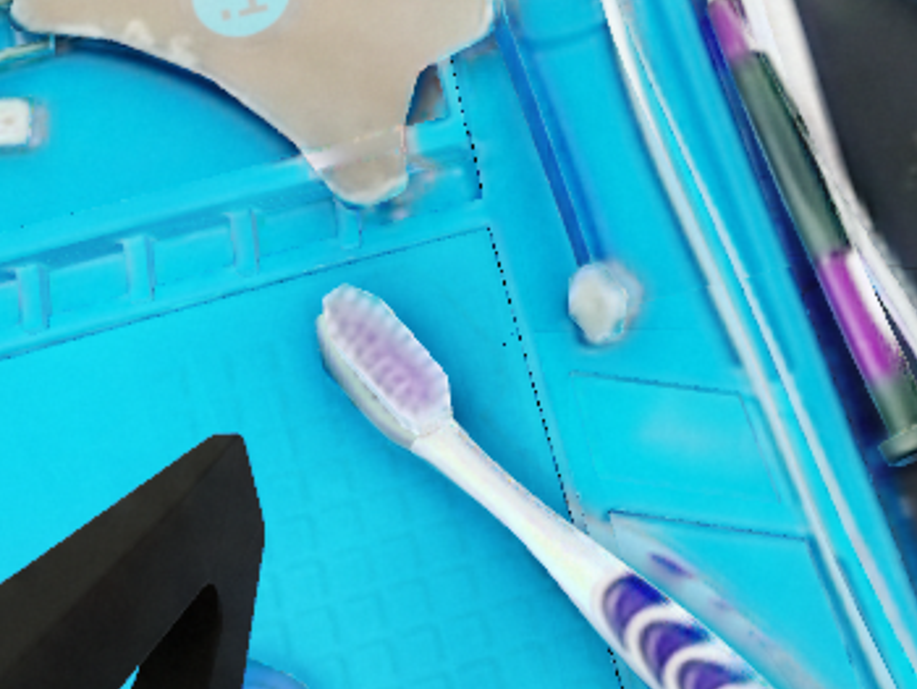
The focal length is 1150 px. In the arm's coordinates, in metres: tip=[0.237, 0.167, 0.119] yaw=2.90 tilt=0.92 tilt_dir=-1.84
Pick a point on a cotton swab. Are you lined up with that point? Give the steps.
Cotton swab: pixel (606, 302)
Spot straight below the gripper: (584, 545)
Error right in the picture ≈ 0.004 m
Error up in the picture ≈ 0.041 m
Picture right, in the arm's axes = (cos(yaw), sin(yaw)) = (cos(2.90), sin(2.90)) = (-0.971, 0.239)
Picture up, in the arm's axes = (-sin(yaw), cos(yaw)) = (-0.239, -0.971)
Move = error right * picture right + error up * picture up = 0.004 * (-0.971, 0.239) + 0.041 * (-0.239, -0.971) = (-0.014, -0.039) m
Target = tip + move = (0.237, 0.167) + (-0.014, -0.039) = (0.223, 0.128) m
Length of the move = sqrt((-0.014)^2 + (-0.039)^2) = 0.041 m
Lined up (within 0.02 m)? 0.041 >= 0.02, so no
